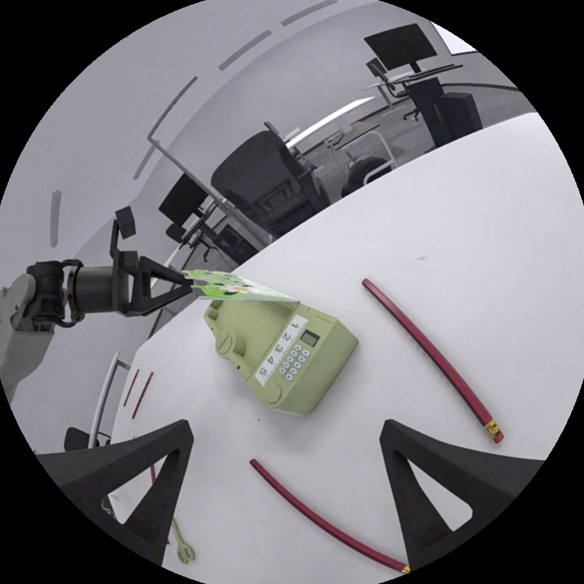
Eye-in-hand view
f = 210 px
The Euclidean distance from the red pencil at <434, 355> to pixel <245, 334> measures 208 millimetres.
Of the red pencil at <434, 355> and pixel <245, 334>, nearest the camera position is the red pencil at <434, 355>.
The green pencil case at <283, 341> lies at a distance from pixel <424, 350> of about 117 millimetres.
Pixel <193, 231> lies at roughly 1654 millimetres from the camera.
